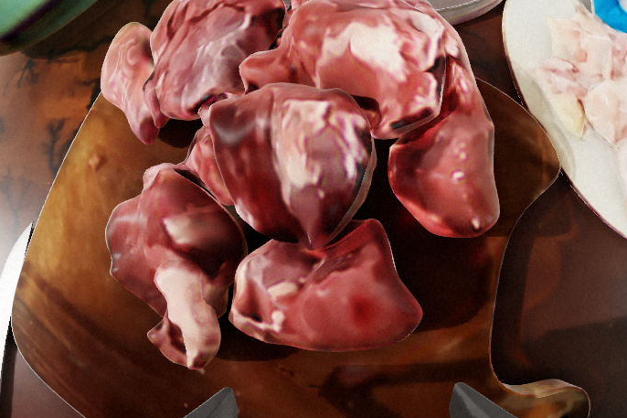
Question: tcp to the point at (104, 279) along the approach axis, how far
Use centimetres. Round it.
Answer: 4 centimetres ahead.

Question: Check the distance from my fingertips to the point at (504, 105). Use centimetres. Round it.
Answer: 16 centimetres in a straight line.

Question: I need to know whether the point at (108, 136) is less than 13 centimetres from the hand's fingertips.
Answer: No.

